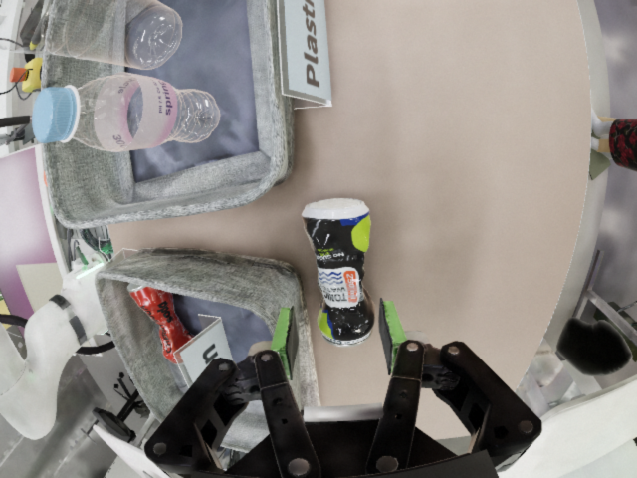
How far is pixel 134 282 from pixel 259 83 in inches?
8.29

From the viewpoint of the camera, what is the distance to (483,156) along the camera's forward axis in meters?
0.218

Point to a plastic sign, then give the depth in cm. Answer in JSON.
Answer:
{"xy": [303, 41], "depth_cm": 16.6}

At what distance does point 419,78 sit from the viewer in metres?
0.204

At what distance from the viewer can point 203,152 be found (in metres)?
0.248

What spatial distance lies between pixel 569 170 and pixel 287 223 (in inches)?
12.31

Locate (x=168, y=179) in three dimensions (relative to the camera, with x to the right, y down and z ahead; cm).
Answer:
(-15.6, -6.2, 25.4)

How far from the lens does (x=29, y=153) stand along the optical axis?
36.3 cm

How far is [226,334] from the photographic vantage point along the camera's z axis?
1.066ft

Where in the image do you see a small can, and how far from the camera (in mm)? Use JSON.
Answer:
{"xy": [329, 222], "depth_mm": 202}

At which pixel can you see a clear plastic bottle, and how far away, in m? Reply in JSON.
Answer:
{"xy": [137, 120], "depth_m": 0.130}

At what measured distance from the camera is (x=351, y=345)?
0.241 metres

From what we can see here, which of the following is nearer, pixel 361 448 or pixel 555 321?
pixel 361 448

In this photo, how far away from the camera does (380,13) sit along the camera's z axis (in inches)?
7.31

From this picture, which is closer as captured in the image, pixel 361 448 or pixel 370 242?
pixel 361 448

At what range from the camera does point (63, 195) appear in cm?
17.5

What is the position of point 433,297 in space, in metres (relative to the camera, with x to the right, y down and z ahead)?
(0.123, 0.062, 0.274)

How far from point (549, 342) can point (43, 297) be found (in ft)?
7.883

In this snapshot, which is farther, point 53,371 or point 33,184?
point 33,184

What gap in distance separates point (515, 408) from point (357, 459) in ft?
0.188
